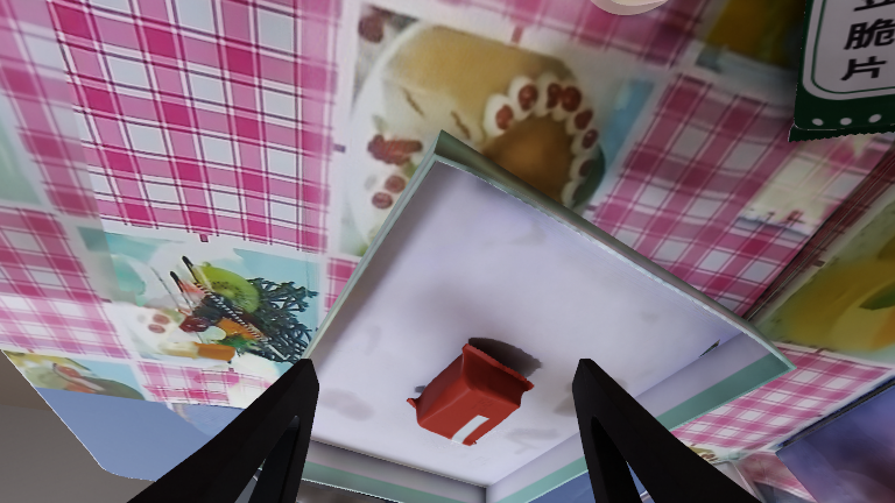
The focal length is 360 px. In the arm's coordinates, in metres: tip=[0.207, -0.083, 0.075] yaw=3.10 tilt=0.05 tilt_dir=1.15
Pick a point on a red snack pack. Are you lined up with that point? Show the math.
Red snack pack: pixel (467, 395)
Going straight down, the gripper lands at: (449, 217)
Gap right in the image ≈ 0.012 m
Gap up in the image ≈ -0.109 m
Image right, in the arm's axes = (cos(yaw), sin(yaw)) = (cos(3.10), sin(3.10)) = (-0.999, 0.042)
Image up, in the arm's axes = (-sin(yaw), cos(yaw)) = (-0.042, -0.999)
Move = gap right × image right + gap up × image up = 0.012 × (-0.999, 0.042) + (-0.109) × (-0.042, -0.999) = (-0.007, 0.109) m
Goal = tip + move = (0.207, -0.083) + (-0.007, 0.109) = (0.200, 0.026) m
Distance to move = √((-0.007)² + 0.109²) = 0.109 m
Lined up (within 0.02 m)? 0.109 ≥ 0.02, so no
